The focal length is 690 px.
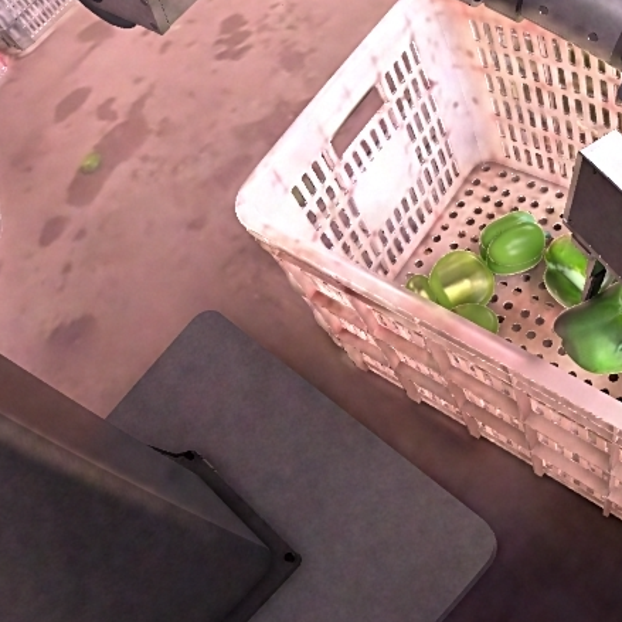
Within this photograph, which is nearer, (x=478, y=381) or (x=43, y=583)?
(x=43, y=583)

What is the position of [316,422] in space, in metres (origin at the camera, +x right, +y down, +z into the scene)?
(0.007, 0.122, 0.746)

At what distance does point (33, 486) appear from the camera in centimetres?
39.5

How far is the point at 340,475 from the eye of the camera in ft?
2.313

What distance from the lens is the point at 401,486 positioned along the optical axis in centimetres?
67.4

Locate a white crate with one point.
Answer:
[568, 437]

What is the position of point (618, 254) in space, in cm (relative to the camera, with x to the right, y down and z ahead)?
(23.2, -4.3, 48.3)

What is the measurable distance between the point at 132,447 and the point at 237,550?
13.7cm

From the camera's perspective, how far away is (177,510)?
0.529m

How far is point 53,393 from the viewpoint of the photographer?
1.751 ft

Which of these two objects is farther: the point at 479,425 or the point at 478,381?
the point at 479,425

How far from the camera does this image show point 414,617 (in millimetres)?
603

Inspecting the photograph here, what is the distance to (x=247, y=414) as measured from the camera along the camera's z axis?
78.5cm

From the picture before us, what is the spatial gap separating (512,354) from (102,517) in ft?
0.990

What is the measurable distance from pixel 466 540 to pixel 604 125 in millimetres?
447

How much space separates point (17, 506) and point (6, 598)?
0.091 meters

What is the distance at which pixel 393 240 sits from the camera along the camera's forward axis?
807mm

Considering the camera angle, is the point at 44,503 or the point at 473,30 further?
the point at 473,30
